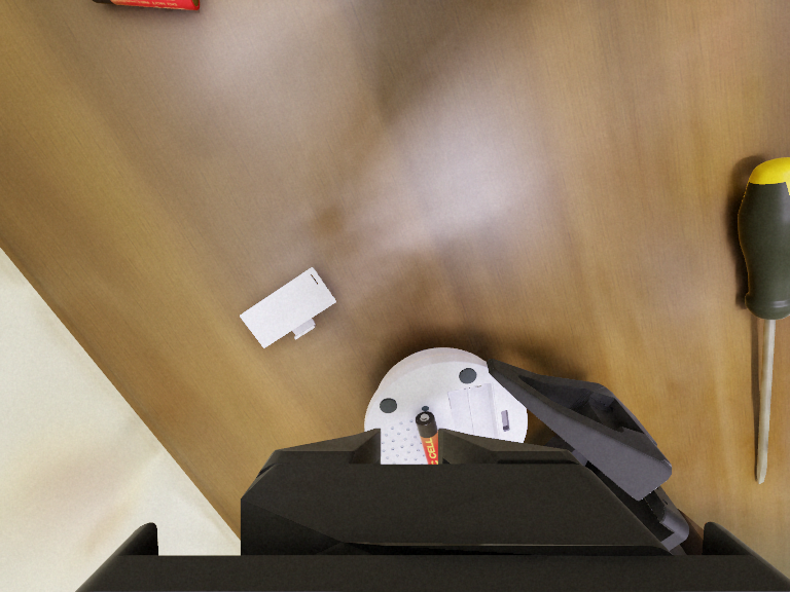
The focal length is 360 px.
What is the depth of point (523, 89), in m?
0.176
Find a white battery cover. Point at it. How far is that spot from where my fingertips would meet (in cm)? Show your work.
Where the fingertips would meet: at (409, 444), depth: about 15.0 cm
White battery cover: at (281, 316), depth: about 20.7 cm
Ahead = object depth - fingertip depth = 20.7 - 15.0 = 5.7 cm
Right of the fingertips: about -7.2 cm
Down from the fingertips: about -5.1 cm
Total distance = sqrt(ahead^2 + right^2 + down^2) = sqrt(5.7^2 + (-7.2)^2 + (-5.1)^2) = 10.5 cm
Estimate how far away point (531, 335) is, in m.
0.221
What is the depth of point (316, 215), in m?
0.192
